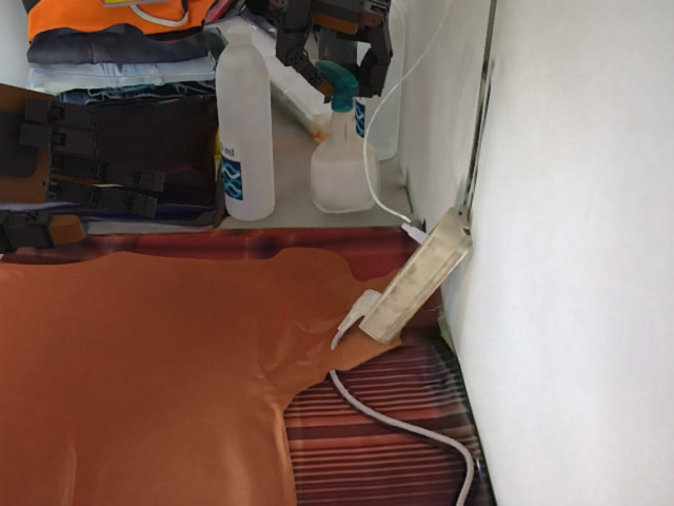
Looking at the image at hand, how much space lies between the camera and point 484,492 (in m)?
0.75

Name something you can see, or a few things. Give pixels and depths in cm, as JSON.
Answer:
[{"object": "white iron cord", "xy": [464, 489], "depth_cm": 74.4}, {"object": "beige power strip", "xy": [447, 242], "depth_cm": 79.2}, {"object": "folded dark grey trousers", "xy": [116, 46], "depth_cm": 124.1}, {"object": "white plastic bottle", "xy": [246, 130], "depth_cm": 105.5}]

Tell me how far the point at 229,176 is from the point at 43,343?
0.36 metres

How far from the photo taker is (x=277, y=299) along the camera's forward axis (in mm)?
978

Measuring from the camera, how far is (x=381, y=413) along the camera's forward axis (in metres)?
0.83

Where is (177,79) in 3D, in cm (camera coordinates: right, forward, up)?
(-27.2, 128.0, 29.5)

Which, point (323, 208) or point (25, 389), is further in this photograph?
point (323, 208)

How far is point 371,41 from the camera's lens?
0.99 metres

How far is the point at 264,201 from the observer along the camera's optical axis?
1.14m

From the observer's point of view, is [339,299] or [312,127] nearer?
[339,299]

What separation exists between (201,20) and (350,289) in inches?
22.14

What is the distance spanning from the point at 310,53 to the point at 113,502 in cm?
108.1

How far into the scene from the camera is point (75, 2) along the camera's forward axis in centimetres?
127.0

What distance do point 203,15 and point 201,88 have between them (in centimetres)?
12.0

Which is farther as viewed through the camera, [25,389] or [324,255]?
[324,255]

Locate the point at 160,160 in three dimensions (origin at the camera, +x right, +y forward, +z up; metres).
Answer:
(-0.260, 1.108, 0.136)

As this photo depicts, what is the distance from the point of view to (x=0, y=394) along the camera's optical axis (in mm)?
839

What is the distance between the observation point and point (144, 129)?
1.18 metres
